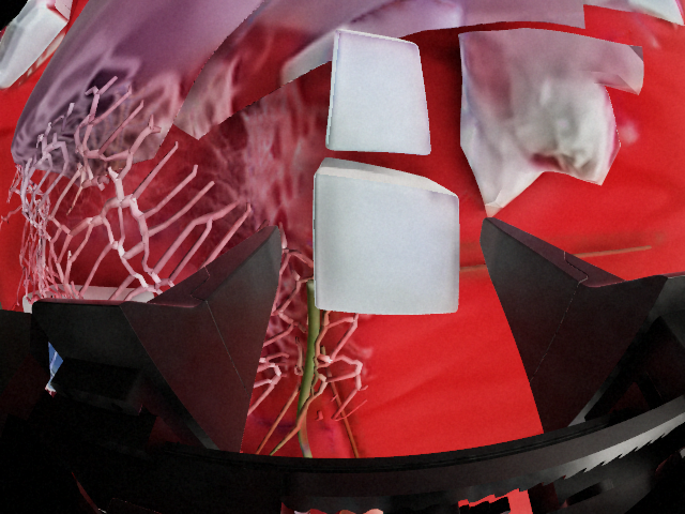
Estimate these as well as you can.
the pink branching mesh at (150, 129) fingertip range: 94 mm.
point (33, 54) lateral position vs fingertips: Left 260 mm.
required lateral move for the crumpled wrapper at (528, 89): Right.
left or right from the gripper to point (551, 38): Right.
sideways move to point (617, 75): Right 88 mm.
